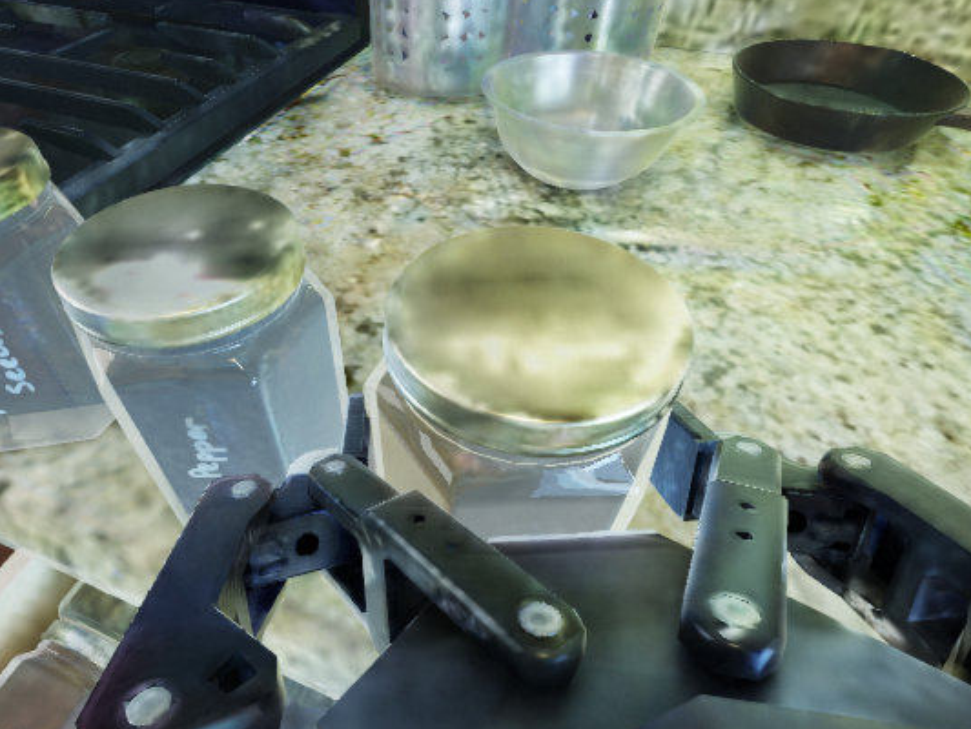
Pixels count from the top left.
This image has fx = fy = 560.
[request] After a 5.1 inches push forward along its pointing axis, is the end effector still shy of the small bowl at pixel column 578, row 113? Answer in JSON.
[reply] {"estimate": true}
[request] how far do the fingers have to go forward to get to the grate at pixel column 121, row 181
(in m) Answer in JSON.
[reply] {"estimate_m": 0.210}
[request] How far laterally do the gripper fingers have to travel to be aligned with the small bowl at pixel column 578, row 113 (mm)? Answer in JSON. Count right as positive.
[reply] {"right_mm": 108}
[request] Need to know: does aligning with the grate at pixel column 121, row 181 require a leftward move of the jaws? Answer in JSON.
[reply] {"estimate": true}
